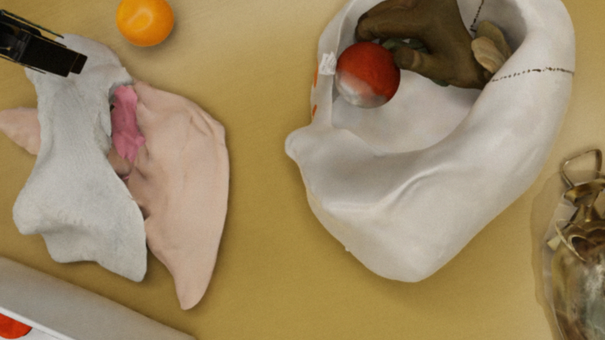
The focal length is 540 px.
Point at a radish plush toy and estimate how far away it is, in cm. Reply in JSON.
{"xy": [372, 83], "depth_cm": 61.1}
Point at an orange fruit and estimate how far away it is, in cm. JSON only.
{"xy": [137, 25], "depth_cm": 70.1}
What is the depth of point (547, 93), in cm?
54.7
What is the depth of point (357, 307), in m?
0.660
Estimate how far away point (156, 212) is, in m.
0.681
